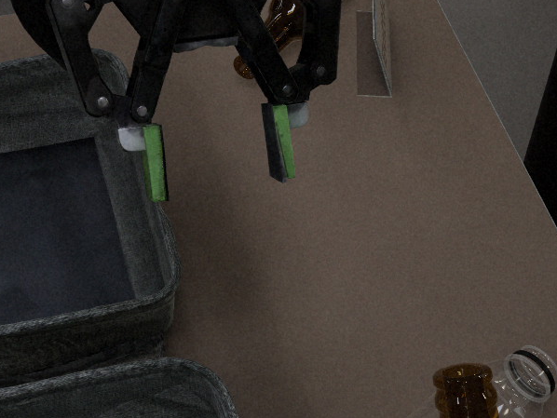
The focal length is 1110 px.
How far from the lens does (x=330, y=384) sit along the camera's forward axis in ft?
2.883

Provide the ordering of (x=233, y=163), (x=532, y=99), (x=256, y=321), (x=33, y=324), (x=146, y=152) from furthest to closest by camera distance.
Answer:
(x=532, y=99)
(x=233, y=163)
(x=256, y=321)
(x=33, y=324)
(x=146, y=152)

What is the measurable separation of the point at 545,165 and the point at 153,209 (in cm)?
87.7

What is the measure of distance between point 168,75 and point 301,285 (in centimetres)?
27.6

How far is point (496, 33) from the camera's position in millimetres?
2405

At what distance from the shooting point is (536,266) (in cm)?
95.8

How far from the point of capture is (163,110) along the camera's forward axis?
1.056m

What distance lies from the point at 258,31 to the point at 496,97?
1.833 m

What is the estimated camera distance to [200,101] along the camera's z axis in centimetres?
106.5

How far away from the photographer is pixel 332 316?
3.013ft

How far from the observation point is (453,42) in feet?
3.701

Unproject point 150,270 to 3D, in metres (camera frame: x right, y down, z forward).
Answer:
(-0.107, 0.052, 0.927)

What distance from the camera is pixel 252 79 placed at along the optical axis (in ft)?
3.561

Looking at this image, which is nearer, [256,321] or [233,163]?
[256,321]

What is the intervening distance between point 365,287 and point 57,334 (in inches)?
10.44

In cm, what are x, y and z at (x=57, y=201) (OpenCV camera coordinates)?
(-19.6, -0.7, 97.7)

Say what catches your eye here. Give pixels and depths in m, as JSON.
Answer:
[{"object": "sign", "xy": [378, 81], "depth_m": 1.087}, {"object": "brown glass bottle", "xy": [466, 399], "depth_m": 0.471}]

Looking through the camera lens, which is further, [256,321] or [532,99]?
[532,99]
